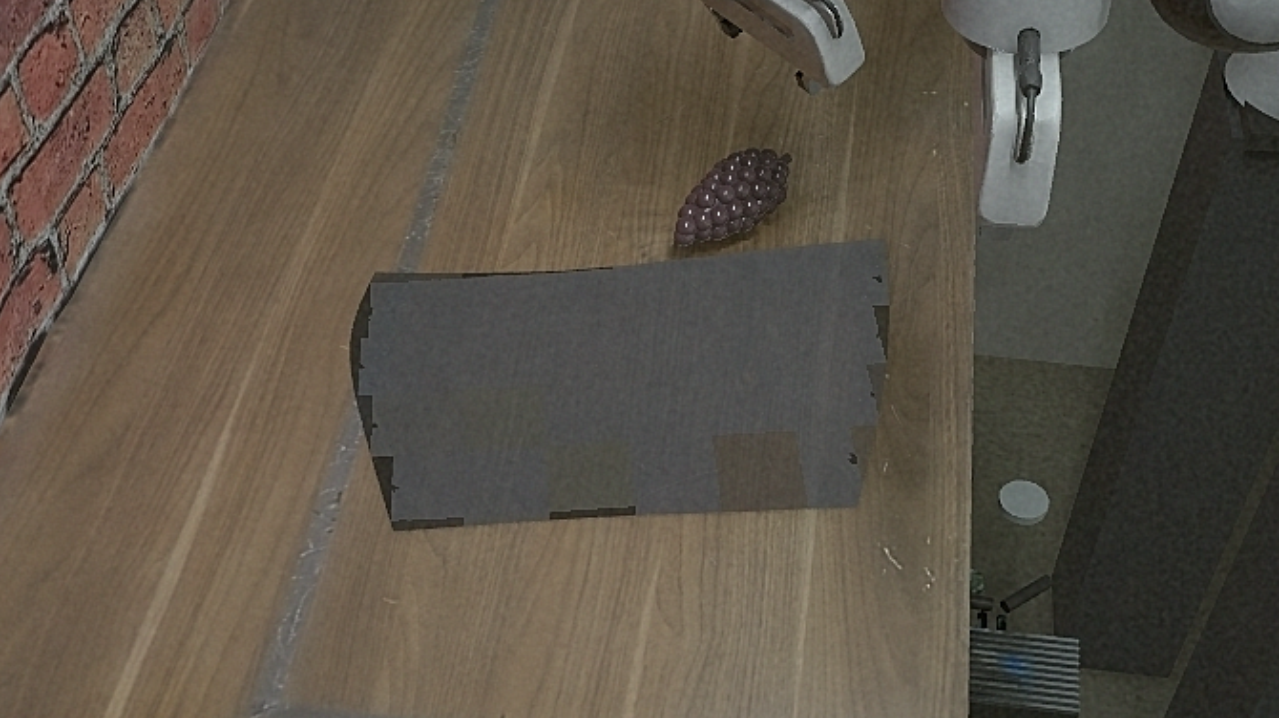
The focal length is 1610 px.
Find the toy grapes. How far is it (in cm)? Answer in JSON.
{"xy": [724, 201], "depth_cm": 132.3}
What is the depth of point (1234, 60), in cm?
145.9
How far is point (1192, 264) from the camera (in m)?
1.546
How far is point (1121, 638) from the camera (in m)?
2.008
